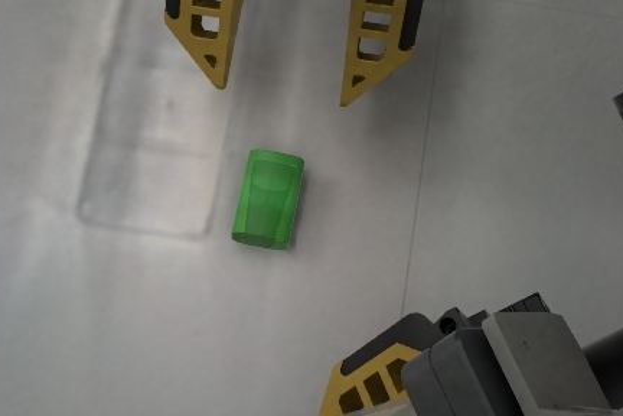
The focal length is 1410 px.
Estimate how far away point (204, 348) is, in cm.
56.4
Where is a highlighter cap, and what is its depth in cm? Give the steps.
Pixel: (274, 179)
Endpoints: (239, 193), (296, 205)
Apparent size = sqrt((296 - 239)^2 + (205 - 193)^2) = 58 px
Physical size ≈ 2.4 cm
Distance from the camera = focal length * physical size / apparent size = 1410 * 2.4 / 58 = 58.3 cm
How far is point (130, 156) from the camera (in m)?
0.599
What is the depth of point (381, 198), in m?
0.592
